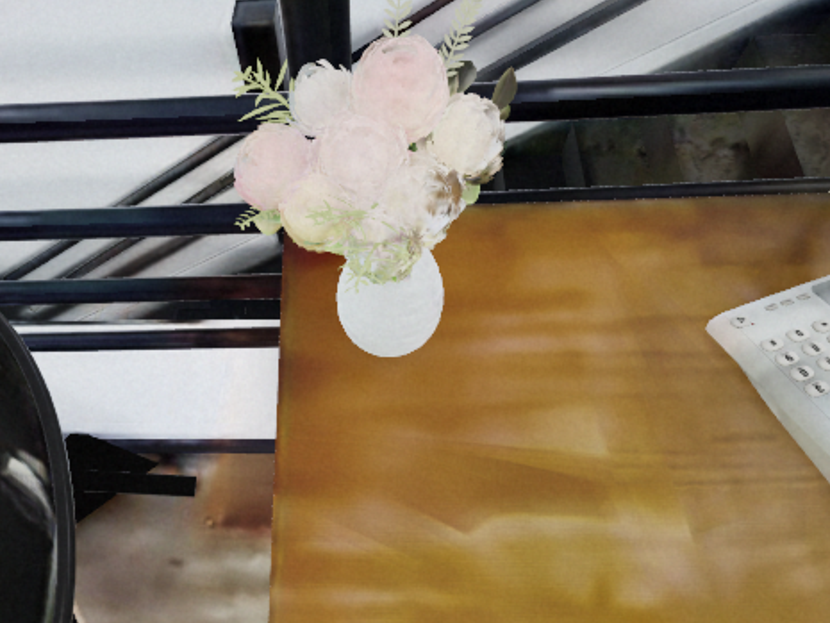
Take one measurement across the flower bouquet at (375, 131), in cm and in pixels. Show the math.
Physical span: about 15.5 cm
Opposite edges: (250, 134), (505, 129)
Apparent span = sqrt((505 - 250)^2 + (134 - 129)^2) = 255 px
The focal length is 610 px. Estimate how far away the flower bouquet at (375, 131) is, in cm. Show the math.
Distance from the camera = focal length * physical span / apparent span = 610 * 15.5 / 255 = 37.1 cm
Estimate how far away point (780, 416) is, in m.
0.58
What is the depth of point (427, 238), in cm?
36.1
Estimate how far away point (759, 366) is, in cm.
57.0
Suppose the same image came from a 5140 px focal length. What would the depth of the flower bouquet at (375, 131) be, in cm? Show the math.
Distance from the camera = focal length * physical span / apparent span = 5140 * 15.5 / 255 = 312.4 cm
